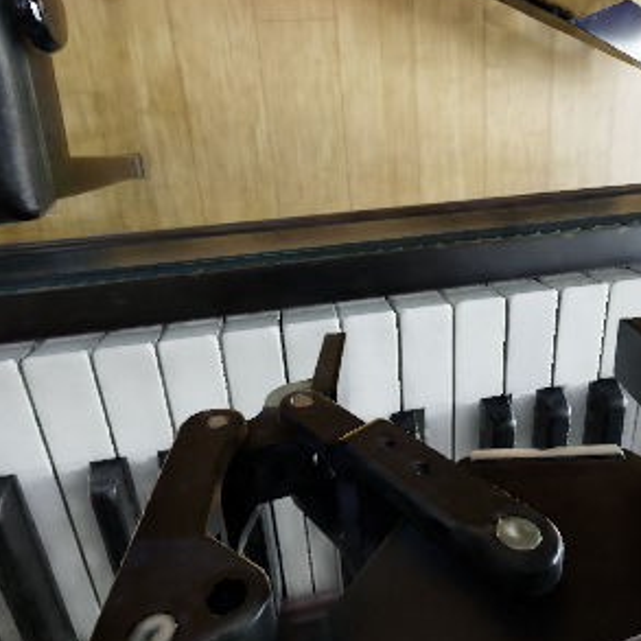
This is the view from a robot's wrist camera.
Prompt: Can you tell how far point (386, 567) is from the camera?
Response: It's 74 millimeters away.

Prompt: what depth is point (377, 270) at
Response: Looks like 204 millimeters.

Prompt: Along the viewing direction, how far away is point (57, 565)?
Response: The camera is 227 millimeters from point (57, 565).

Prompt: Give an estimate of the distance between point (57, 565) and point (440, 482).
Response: Somewhere around 209 millimeters.

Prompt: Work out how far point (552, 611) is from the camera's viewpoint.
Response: Approximately 63 millimeters.

